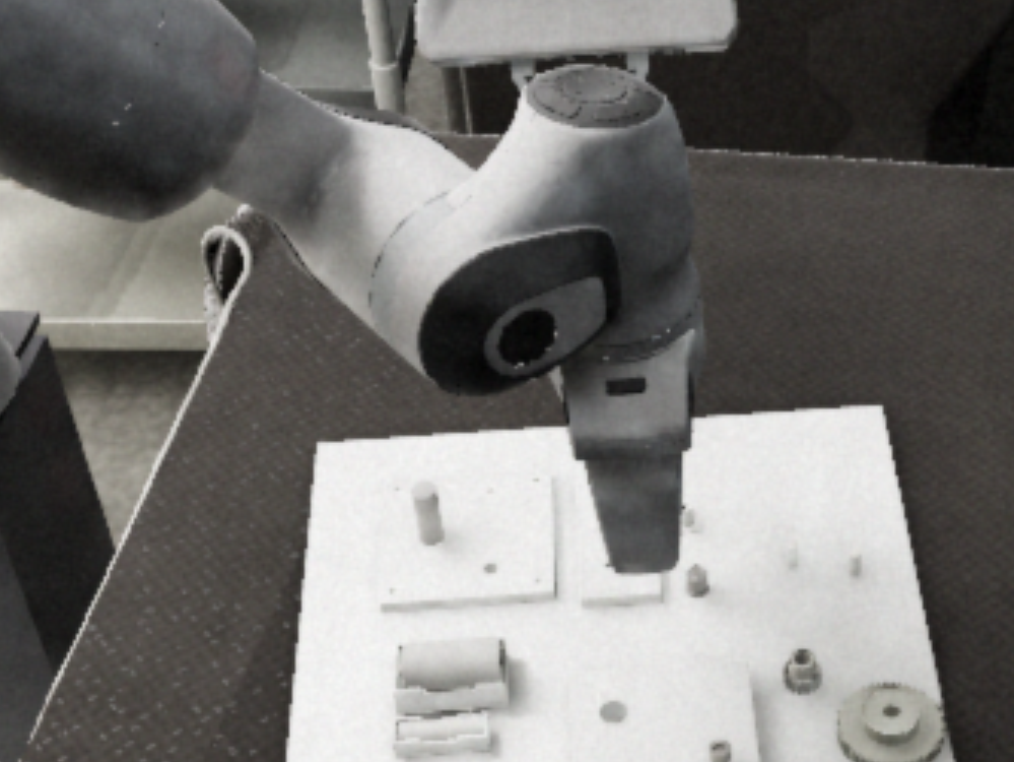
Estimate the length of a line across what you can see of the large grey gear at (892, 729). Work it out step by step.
Actual size ≈ 6.1 cm
Opposite edges: (837, 729), (943, 729)
Size in pixels = 943 - 837 = 106 px
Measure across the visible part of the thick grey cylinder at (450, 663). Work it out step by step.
Actual size ≈ 6.0 cm
Opposite edges: (399, 667), (502, 660)
Size in pixels = √((502 - 399)² + (667 - 660)²) = 103 px
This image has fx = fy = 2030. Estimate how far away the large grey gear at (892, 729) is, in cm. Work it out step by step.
Distance = focal length × actual size / size in pixels = 2030 × 6.1 / 106 = 116.8 cm
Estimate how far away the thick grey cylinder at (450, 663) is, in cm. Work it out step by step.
Distance = focal length × actual size / size in pixels = 2030 × 6.0 / 103 = 118.3 cm
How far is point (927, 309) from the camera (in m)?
1.469
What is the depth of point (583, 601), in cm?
125.5
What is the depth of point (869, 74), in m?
2.269
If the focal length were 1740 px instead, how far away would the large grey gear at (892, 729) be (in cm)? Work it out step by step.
Distance = focal length × actual size / size in pixels = 1740 × 6.1 / 106 = 100.1 cm
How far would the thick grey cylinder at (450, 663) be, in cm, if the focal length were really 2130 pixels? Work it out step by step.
Distance = focal length × actual size / size in pixels = 2130 × 6.0 / 103 = 124.1 cm
